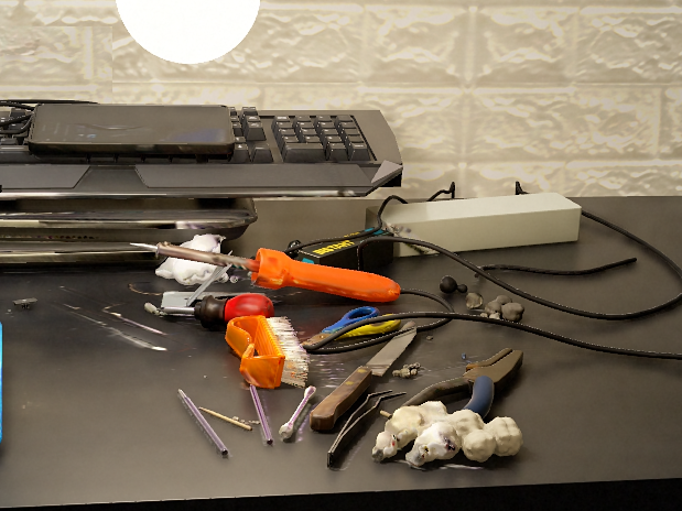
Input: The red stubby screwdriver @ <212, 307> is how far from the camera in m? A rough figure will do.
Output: Maybe 1.1 metres.
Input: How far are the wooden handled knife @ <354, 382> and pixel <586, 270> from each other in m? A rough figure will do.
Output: About 0.3 metres apart.
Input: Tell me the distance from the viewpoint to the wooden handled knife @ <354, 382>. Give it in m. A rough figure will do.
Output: 1.0 metres.
